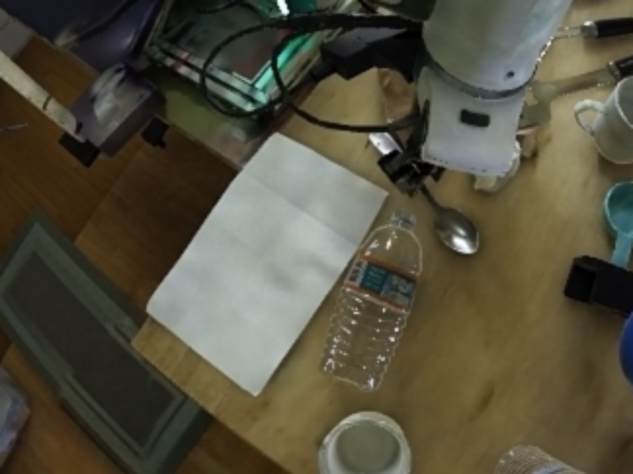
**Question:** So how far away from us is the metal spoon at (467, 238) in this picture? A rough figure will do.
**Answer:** 50 centimeters

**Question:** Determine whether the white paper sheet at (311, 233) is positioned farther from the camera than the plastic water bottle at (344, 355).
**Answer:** yes

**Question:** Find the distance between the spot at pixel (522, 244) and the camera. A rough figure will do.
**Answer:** 50 centimeters

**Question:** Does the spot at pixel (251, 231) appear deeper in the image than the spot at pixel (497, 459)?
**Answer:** yes

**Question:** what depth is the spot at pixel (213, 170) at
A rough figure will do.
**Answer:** 162 centimeters

